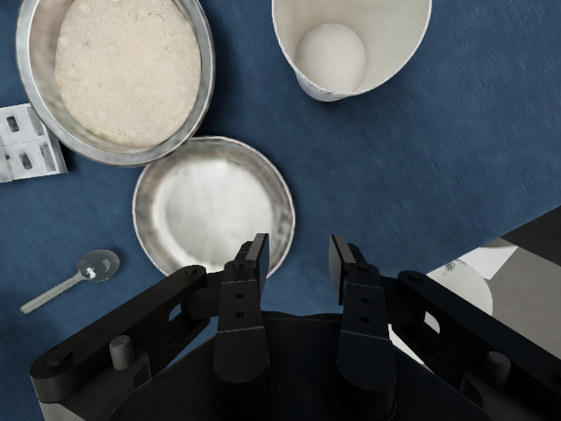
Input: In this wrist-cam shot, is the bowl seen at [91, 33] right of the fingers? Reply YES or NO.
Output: NO
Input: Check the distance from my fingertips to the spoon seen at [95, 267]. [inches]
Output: The fingertips are 8.6 inches from the spoon seen at [95, 267].
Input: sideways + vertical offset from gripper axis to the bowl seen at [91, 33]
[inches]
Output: To center the bowl seen at [91, 33] on the tool axis, the gripper moves 5.8 inches to the left and 5.2 inches up.
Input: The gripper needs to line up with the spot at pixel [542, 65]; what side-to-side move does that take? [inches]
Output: Estimate: 6.9 inches to the right.
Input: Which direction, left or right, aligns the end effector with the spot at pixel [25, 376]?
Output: The answer is left.
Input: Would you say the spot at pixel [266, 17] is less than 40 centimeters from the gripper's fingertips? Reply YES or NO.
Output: YES
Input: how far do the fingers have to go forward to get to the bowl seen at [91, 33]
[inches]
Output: About 2.6 inches along the axis.
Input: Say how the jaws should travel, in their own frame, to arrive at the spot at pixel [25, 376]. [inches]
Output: Measured from the fingertips in the gripper's own frame, the spot at pixel [25, 376] lies 11.7 inches to the left, 7.7 inches down and 3.1 inches forward.
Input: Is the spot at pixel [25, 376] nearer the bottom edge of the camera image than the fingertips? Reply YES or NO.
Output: YES.
